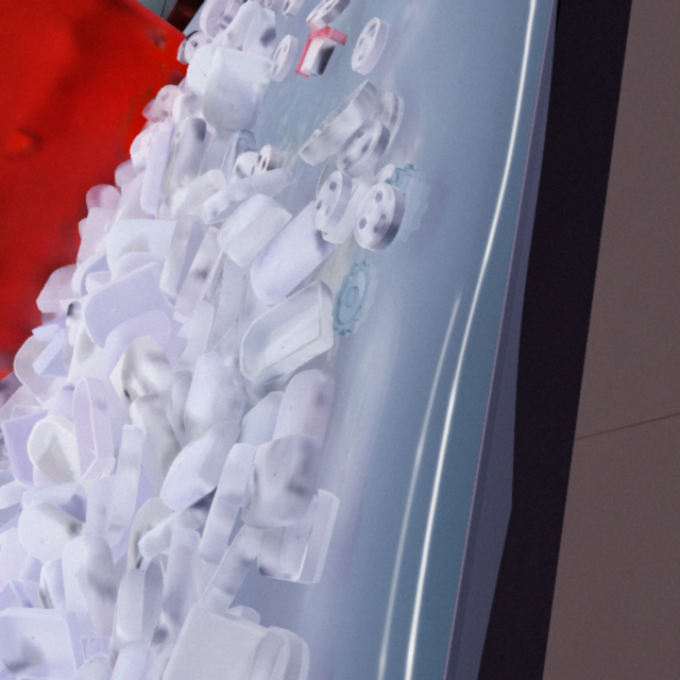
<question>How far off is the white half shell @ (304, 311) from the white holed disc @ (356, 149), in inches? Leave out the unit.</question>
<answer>1.9</answer>
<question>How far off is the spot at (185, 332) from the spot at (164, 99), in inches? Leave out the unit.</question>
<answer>7.1</answer>
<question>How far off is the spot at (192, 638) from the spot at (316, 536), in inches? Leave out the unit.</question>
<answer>1.7</answer>
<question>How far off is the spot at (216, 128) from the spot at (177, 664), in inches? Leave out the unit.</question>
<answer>9.2</answer>
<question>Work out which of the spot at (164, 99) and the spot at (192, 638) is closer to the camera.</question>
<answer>spot at (192, 638)</answer>
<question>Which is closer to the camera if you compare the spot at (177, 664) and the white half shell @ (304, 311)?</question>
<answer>spot at (177, 664)</answer>
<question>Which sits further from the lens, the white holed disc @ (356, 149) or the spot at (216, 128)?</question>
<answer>spot at (216, 128)</answer>
